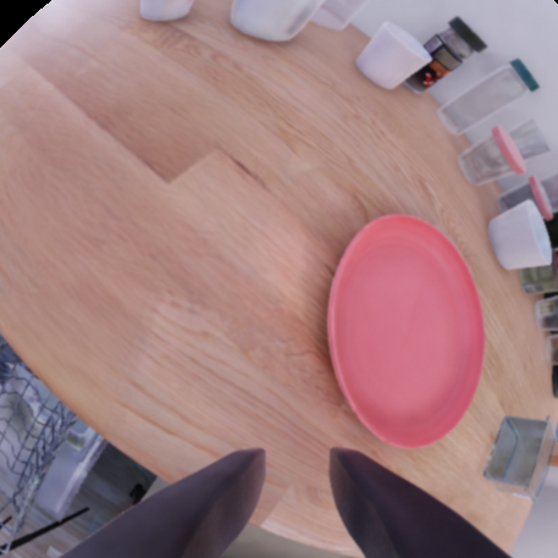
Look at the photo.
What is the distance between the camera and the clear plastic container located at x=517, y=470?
8 in.
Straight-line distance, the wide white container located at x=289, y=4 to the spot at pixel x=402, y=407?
17 in.
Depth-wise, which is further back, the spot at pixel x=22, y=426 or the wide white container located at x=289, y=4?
The spot at pixel x=22, y=426.
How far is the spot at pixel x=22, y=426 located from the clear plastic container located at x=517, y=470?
43 in.
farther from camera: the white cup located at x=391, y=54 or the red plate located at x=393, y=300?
The white cup.
